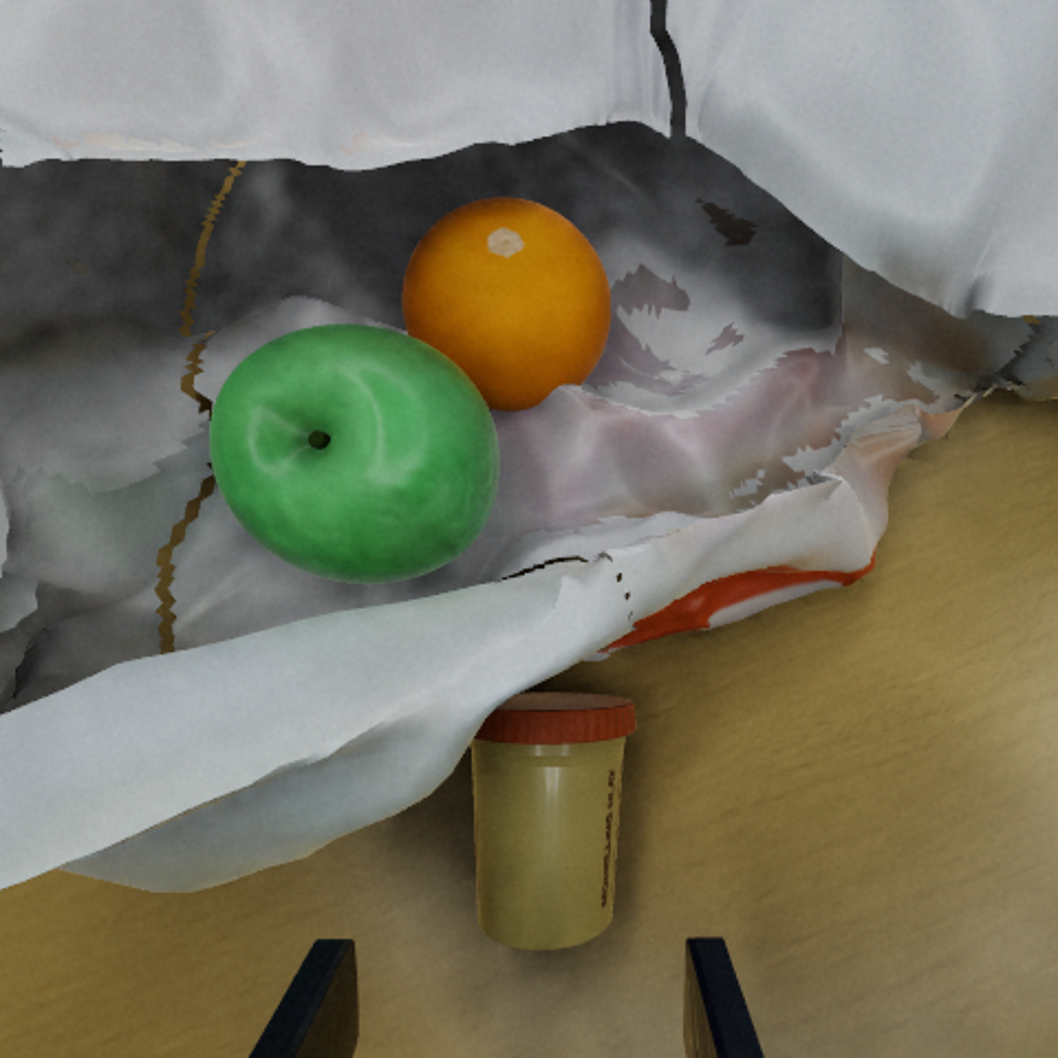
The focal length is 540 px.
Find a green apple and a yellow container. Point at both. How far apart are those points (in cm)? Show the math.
Green apple: pixel (344, 426), depth ≈ 13.8 cm
Yellow container: pixel (519, 884), depth ≈ 13.2 cm
Gap in the image plane ≈ 12.2 cm
Depth gap = 13.8 - 13.2 = 0.6 cm
Total distance = √(gap in the image plane² + depth gap²) = √(12.2² + 0.6²) = 12.2 cm
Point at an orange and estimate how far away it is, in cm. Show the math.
Position in the image: (554, 307)
Opposite edges: (432, 225), (592, 372)
Size in pixels = √((592 - 432)² + (372 - 225)²) = 217 px
Actual size ≈ 7.1 cm
Depth = focal length × actual size / size in pixels = 540 × 7.1 / 217 = 17.7 cm
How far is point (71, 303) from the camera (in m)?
0.186
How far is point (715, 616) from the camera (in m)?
0.182
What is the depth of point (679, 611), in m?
0.180
